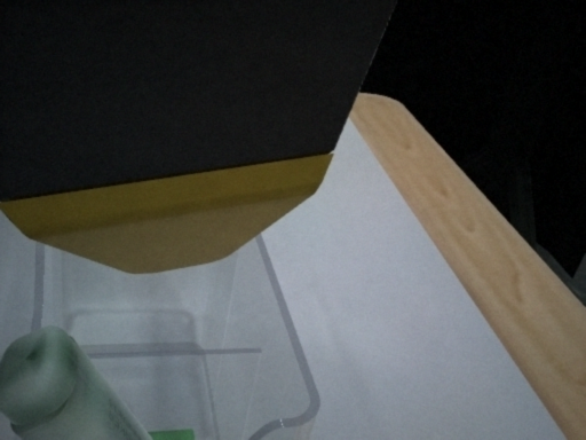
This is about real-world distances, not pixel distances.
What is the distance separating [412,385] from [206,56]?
25.4cm

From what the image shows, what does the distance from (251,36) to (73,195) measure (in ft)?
0.080

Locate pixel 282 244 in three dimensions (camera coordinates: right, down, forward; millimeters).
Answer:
(-6, 15, 372)

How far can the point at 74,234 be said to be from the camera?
0.068 metres

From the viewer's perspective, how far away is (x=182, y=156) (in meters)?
0.066

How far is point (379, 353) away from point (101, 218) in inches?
9.97

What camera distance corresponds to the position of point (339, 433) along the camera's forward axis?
0.257 m

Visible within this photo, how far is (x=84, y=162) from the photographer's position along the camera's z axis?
6.3 cm

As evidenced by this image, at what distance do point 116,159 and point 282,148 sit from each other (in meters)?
0.018

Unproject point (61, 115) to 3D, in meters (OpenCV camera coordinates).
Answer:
(-0.022, -0.010, 0.060)

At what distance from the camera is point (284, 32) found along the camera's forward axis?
62mm

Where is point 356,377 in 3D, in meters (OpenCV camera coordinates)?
(0.029, 0.072, 0.287)

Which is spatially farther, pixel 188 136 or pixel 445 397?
pixel 445 397

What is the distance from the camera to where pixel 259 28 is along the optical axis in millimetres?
61

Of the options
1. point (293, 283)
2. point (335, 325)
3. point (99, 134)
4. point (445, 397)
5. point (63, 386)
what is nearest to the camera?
point (99, 134)

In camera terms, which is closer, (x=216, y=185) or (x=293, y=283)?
(x=216, y=185)

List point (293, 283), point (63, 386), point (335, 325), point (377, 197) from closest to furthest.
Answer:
point (63, 386) → point (335, 325) → point (293, 283) → point (377, 197)

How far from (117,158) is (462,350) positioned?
0.283 metres

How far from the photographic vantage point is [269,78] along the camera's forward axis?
0.210ft

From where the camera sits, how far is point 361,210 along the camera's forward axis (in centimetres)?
42.7

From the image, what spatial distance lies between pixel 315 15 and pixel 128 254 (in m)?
0.041

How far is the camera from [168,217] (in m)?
0.070

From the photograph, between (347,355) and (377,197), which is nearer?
(347,355)
